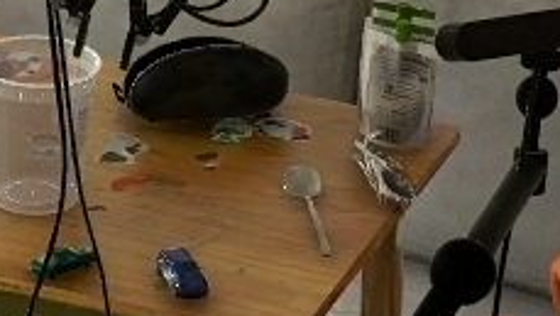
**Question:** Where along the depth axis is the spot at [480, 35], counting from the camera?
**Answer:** ~8.3 feet

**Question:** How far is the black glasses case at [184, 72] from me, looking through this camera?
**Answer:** ~10.9 feet

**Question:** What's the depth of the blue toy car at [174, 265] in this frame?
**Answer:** ~10.0 feet

